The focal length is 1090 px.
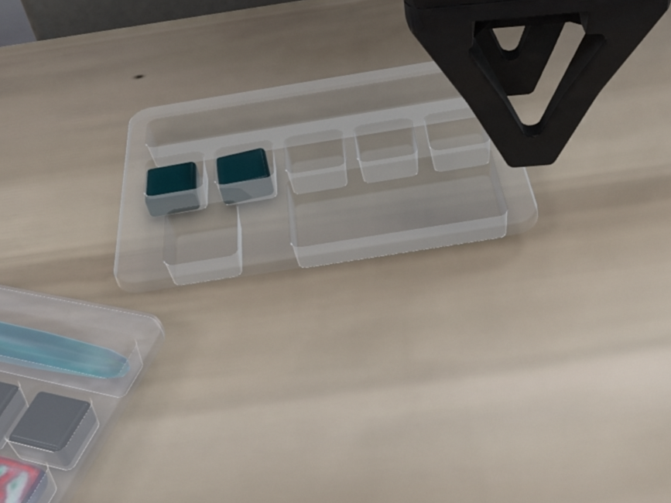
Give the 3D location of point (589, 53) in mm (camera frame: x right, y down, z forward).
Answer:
(69, -54, 298)

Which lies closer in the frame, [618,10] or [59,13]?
[618,10]

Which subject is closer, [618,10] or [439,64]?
[618,10]

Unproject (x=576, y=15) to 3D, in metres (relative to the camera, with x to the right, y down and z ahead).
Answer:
(0.063, -0.062, 0.285)

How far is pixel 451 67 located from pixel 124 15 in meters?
0.347

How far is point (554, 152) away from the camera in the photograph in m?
0.333

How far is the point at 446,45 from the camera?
0.288 m

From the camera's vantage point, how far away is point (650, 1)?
0.272 m

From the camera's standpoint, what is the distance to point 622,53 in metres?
0.293

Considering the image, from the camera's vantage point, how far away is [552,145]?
330 mm

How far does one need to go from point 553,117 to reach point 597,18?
0.152ft

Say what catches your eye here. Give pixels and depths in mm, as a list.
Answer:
- clear compartment tray (381, 182): 413 mm

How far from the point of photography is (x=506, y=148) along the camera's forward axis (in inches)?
13.04

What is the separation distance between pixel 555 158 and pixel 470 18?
2.88 inches

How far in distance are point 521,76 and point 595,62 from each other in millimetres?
64

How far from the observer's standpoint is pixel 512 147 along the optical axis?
1.086ft

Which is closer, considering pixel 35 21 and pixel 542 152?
pixel 542 152

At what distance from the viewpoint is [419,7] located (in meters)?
0.277
